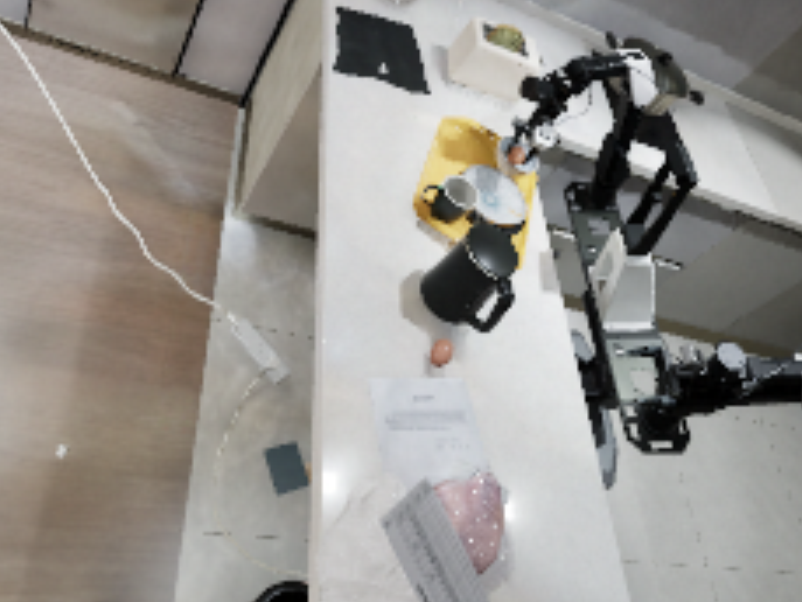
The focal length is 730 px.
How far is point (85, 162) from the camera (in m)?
2.258
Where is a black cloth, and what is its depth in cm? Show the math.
Location: (369, 40)
Endpoints: (337, 38), (423, 62)
Apparent size = √((423 − 337)² + (62 − 38)²) = 89 px
Physical size ≈ 24.8 cm
Depth = focal length × physical size ÷ apparent size = 730 × 24.8 ÷ 89 = 203.4 cm
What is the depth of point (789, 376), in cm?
151.3
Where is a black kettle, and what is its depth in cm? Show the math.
Location: (464, 274)
Endpoints: (441, 318), (514, 245)
Apparent size = √((514 − 441)² + (318 − 245)²) = 103 px
Physical size ≈ 20.9 cm
Depth = focal length × physical size ÷ apparent size = 730 × 20.9 ÷ 103 = 148.1 cm
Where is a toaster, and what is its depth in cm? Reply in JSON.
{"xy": [471, 47], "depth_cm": 192.8}
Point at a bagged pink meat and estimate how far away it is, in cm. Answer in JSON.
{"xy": [467, 505], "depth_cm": 121.8}
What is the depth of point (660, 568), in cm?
242.7
